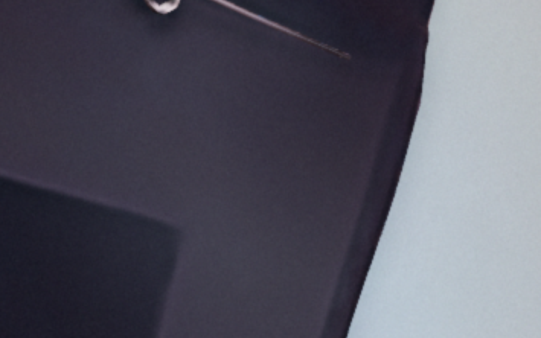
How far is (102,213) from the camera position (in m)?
0.195

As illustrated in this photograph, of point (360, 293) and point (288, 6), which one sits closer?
point (288, 6)

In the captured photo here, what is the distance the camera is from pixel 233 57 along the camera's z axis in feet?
0.704

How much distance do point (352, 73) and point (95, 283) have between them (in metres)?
0.094

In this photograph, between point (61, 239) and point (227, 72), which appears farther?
point (227, 72)

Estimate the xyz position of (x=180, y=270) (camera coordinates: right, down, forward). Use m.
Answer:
(-0.022, 0.025, 0.209)

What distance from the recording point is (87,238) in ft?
0.633

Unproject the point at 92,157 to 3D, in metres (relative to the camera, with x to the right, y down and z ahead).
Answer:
(-0.040, -0.003, 0.192)

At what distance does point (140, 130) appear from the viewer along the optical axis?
20.0cm

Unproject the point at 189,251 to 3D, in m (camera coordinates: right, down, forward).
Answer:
(-0.020, 0.020, 0.210)

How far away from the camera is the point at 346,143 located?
24.1 cm

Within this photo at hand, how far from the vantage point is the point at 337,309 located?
243mm

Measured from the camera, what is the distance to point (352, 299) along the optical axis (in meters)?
0.247

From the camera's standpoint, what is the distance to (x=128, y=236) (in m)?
0.199

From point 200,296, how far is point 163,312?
0.011m

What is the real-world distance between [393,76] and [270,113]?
4.7cm

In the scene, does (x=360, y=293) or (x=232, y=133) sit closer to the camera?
(x=232, y=133)

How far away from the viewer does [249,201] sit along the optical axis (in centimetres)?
22.1

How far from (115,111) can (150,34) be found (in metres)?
0.020

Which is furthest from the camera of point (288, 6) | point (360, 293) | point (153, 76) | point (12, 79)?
point (360, 293)

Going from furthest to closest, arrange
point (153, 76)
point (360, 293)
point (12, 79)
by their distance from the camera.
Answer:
point (360, 293), point (153, 76), point (12, 79)

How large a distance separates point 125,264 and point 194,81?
0.047 m

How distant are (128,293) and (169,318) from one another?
0.045 feet
